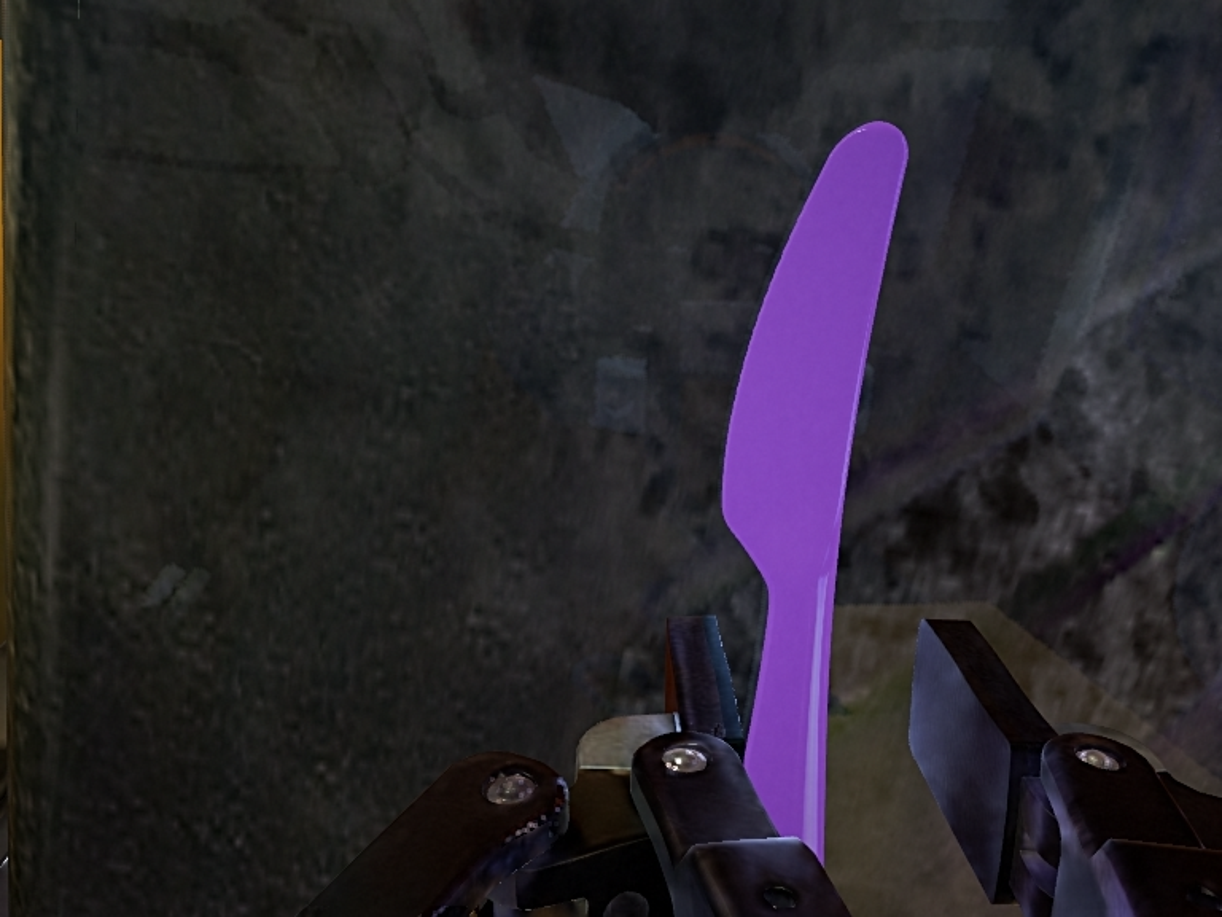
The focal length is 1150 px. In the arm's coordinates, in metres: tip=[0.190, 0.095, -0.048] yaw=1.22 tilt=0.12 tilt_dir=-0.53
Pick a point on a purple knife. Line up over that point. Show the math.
Purple knife: at (812, 316)
Going straight down, the gripper lands at: (772, 566)
Offset right in the picture ≈ 0.004 m
Offset up in the picture ≈ 0.046 m
Picture right, in the arm's axes = (cos(yaw), sin(yaw)) = (cos(1.22), sin(1.22)) = (0.344, 0.939)
Picture up, in the arm's axes = (-sin(yaw), cos(yaw)) = (-0.939, 0.344)
Move = offset right * picture right + offset up * picture up = 0.004 * (0.344, 0.939) + 0.046 * (-0.939, 0.344) = (-0.042, 0.020) m
Goal = tip + move = (0.190, 0.095) + (-0.042, 0.020) = (0.148, 0.115) m
Length of the move = sqrt((-0.042)^2 + 0.020^2) = 0.047 m
Lined up before the move (within 0.02 m)? 0.047 >= 0.02, so no
